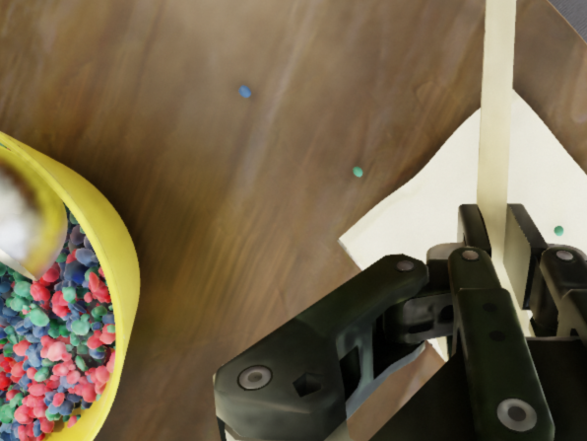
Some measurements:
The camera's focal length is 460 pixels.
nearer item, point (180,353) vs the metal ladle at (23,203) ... The metal ladle at (23,203).
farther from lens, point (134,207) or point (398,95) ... Point (134,207).
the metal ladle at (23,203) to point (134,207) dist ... 3.3 inches.
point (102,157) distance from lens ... 10.4 inches.
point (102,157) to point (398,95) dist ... 6.0 inches.
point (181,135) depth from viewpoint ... 10.0 inches.
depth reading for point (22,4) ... 10.1 inches.
